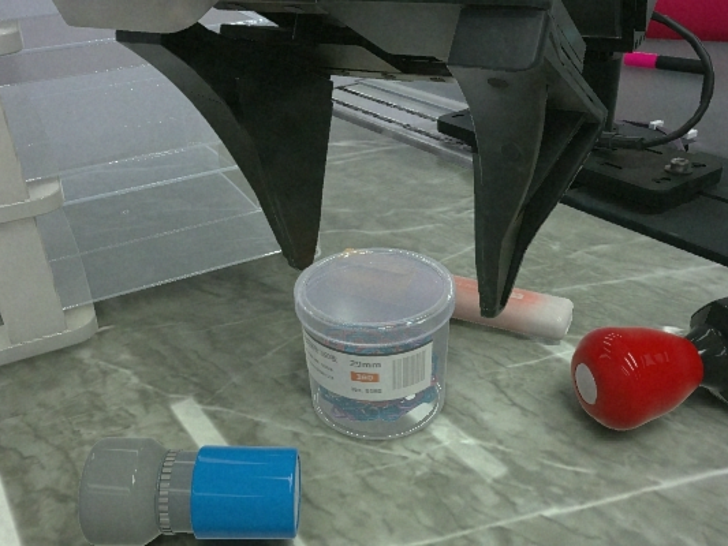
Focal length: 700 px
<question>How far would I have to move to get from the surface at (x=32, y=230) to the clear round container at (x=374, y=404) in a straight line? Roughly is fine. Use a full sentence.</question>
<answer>In the real scene, the surface at (x=32, y=230) and the clear round container at (x=374, y=404) are separated by 0.16 m, point to point.</answer>
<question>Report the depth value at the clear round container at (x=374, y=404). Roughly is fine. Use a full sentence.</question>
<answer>The distance between the lens and the clear round container at (x=374, y=404) is 0.25 m.</answer>
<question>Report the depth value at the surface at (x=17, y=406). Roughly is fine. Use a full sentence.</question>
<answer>The estimated depth of the surface at (x=17, y=406) from the camera is 0.28 m.</answer>
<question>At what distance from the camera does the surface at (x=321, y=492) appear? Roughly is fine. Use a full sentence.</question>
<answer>The surface at (x=321, y=492) lies at roughly 0.24 m from the camera.</answer>
